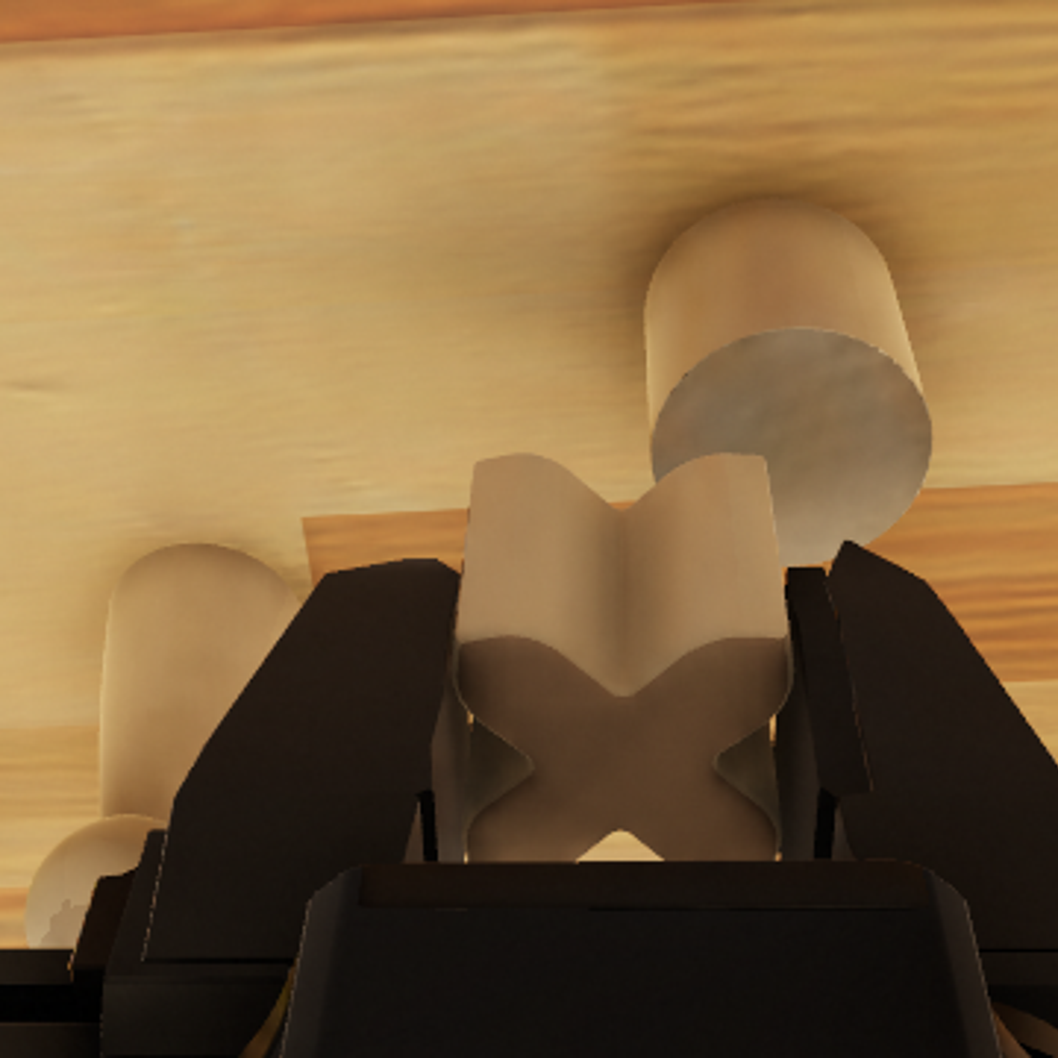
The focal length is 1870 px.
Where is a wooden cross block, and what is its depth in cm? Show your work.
Location: (568, 703)
Opposite edges: (452, 656), (792, 656)
Size in pixels = 792 − 452 = 340 px
Actual size ≈ 2.4 cm
Distance from the camera = focal length × actual size / size in pixels = 1870 × 2.4 / 340 = 13.2 cm
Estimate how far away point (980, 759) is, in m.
0.120
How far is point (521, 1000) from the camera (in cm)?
7.5
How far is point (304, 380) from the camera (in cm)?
21.9
